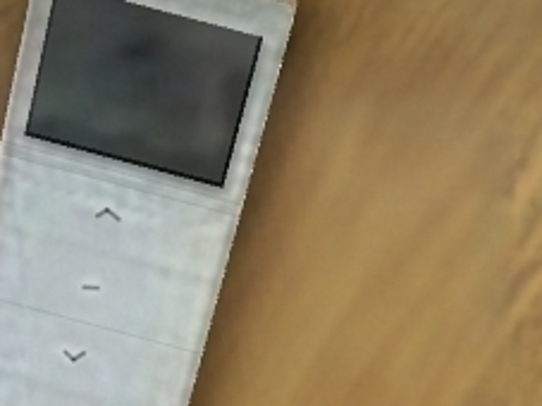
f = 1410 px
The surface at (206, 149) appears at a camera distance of twenty-four centimetres.
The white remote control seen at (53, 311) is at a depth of twenty-five centimetres.
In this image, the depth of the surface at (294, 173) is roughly twenty-five centimetres.
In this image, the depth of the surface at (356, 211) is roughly twenty-six centimetres.
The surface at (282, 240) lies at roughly twenty-six centimetres from the camera.
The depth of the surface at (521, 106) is twenty-five centimetres.
